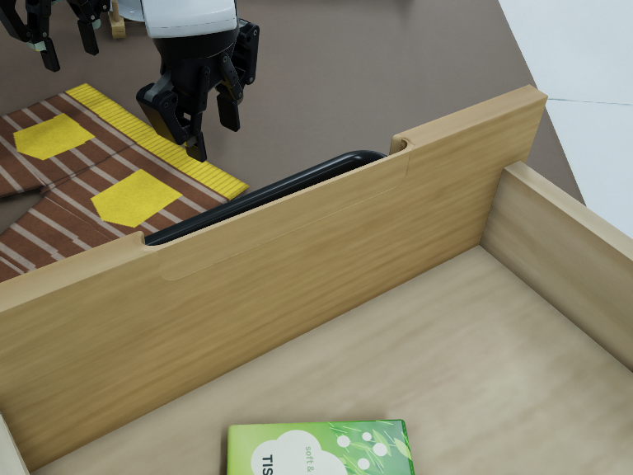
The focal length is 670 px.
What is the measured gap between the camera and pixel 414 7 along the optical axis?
113.1cm

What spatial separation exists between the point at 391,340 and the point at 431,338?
0.020 m

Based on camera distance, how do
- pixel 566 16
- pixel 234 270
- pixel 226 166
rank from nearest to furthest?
pixel 234 270
pixel 226 166
pixel 566 16

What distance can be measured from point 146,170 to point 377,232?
1.609 ft

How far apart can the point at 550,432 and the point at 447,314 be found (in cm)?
7.8

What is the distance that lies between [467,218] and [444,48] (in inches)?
28.73

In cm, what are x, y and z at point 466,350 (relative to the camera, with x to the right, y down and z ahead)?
(7.5, 5.6, 33.7)

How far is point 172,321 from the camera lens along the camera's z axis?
27.3cm

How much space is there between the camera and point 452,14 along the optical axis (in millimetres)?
1123

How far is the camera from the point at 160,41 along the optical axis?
548mm

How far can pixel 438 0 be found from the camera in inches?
45.66

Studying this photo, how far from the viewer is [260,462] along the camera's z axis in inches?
10.40

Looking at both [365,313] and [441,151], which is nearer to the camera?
[441,151]

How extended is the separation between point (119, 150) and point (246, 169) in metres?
0.148

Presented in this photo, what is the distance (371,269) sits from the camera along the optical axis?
340 millimetres

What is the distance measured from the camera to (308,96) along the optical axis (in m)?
0.903

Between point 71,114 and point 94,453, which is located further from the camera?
point 71,114

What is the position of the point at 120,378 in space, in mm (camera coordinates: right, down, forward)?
(-80, 57, 275)

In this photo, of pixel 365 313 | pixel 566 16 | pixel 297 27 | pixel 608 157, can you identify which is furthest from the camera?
pixel 566 16

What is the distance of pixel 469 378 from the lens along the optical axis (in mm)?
325

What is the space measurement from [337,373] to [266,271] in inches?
2.67

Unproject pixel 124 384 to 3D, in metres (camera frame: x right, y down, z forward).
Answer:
(-0.080, 0.061, 0.279)
